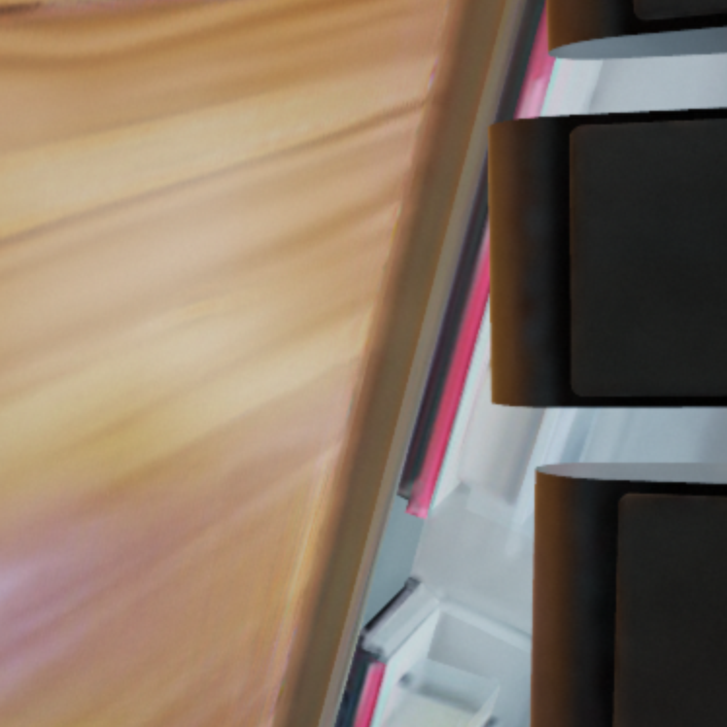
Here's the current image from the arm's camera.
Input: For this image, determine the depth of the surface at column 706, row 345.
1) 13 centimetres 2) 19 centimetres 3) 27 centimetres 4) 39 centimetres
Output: 1
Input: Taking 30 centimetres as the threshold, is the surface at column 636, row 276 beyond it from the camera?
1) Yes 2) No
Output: 2
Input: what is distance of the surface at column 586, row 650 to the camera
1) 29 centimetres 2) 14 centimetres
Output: 2
